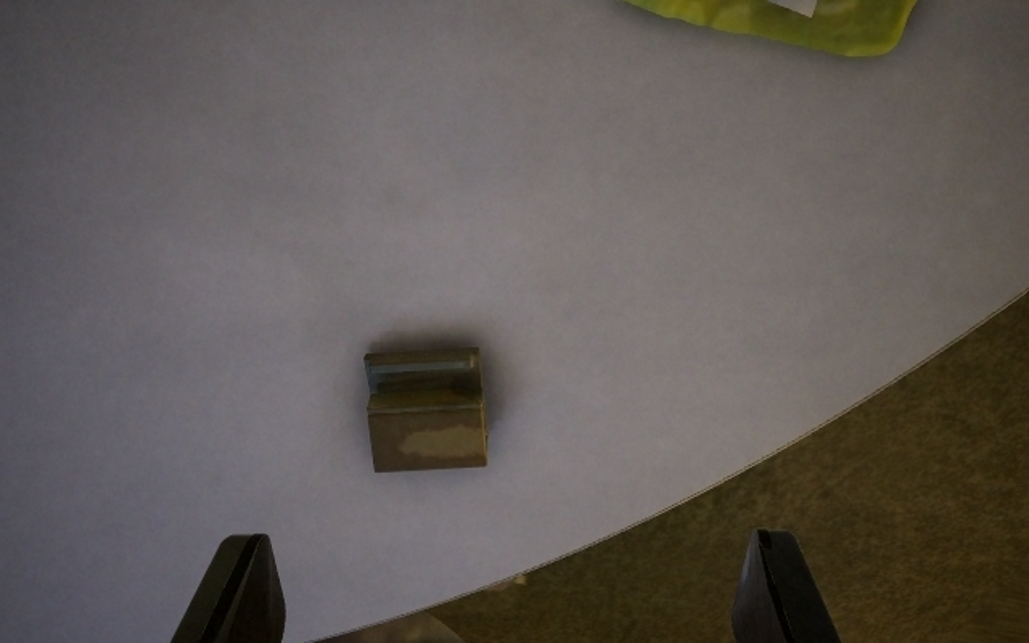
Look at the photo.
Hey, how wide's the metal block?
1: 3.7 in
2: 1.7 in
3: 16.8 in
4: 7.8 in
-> 2
